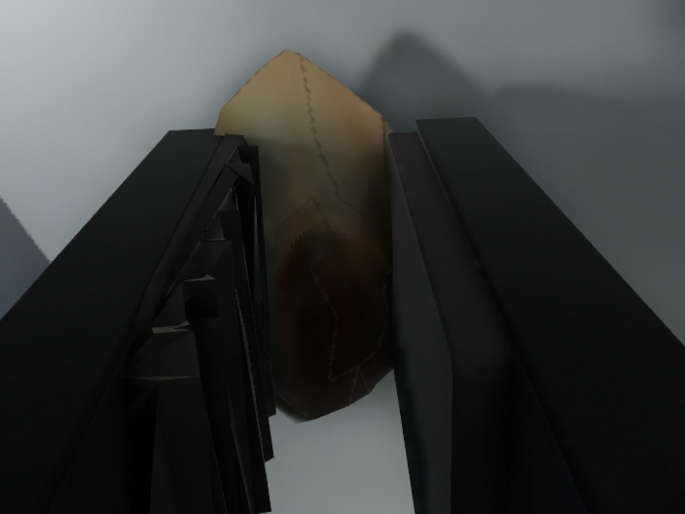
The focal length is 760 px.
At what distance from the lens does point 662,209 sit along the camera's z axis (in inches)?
4.55

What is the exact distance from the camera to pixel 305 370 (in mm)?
85

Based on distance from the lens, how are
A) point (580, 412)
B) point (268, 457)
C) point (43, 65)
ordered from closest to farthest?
point (580, 412) → point (268, 457) → point (43, 65)

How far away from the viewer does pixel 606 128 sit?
0.362 ft

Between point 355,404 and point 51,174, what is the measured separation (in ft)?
0.198

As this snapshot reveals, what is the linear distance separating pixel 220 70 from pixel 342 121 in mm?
37

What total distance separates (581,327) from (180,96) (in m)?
0.082

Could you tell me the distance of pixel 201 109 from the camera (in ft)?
0.356

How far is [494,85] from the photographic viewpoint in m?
0.108

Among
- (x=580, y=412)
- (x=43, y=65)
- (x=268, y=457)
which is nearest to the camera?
(x=580, y=412)

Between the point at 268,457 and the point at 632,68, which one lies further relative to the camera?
the point at 632,68

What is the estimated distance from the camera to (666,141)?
11.1cm

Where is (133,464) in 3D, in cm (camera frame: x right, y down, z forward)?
(-1.1, 1.1, 3.9)

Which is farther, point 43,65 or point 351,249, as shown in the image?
point 43,65

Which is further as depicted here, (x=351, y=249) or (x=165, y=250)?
(x=351, y=249)

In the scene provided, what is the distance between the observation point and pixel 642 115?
0.360 feet

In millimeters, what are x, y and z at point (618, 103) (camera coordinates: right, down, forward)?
(40, -22, 109)

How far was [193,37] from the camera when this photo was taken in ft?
0.343

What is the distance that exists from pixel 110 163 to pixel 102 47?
0.017 metres

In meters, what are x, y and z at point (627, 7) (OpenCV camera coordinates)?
(0.039, -0.034, 0.104)

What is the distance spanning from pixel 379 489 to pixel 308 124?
0.267 feet

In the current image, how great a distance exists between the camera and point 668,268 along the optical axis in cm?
11.9

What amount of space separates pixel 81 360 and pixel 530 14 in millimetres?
86
